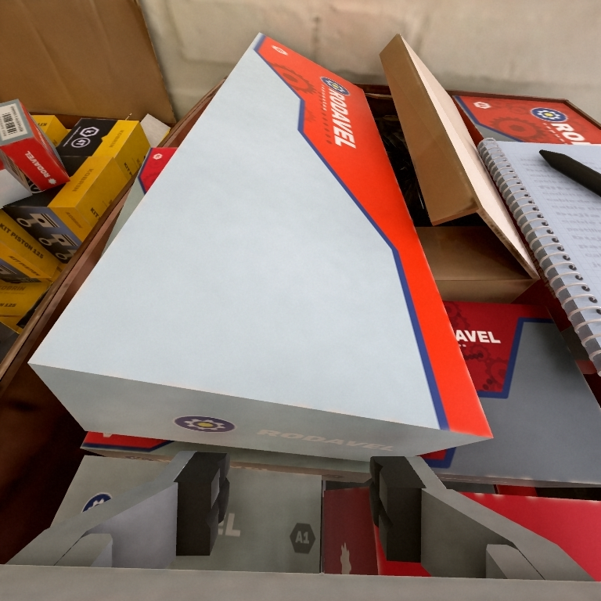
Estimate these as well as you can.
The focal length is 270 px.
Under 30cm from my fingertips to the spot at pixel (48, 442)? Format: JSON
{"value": true}
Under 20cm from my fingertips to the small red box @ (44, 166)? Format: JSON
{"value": false}
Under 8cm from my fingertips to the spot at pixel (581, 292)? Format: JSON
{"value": false}
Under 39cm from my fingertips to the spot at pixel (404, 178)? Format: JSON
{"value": true}
